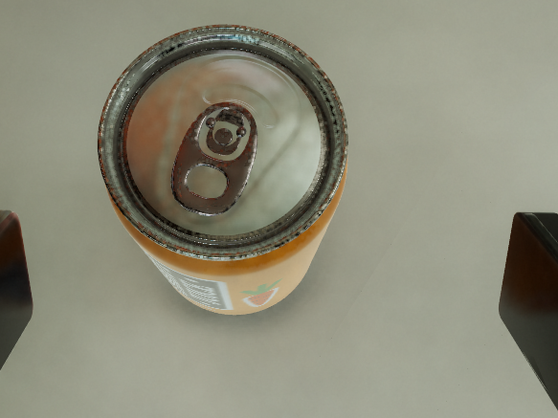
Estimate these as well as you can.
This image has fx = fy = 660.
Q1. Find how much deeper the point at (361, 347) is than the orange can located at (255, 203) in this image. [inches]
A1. Approx. 3.7 inches.

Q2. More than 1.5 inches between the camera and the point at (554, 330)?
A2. Yes.

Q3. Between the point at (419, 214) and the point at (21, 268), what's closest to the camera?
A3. The point at (21, 268).

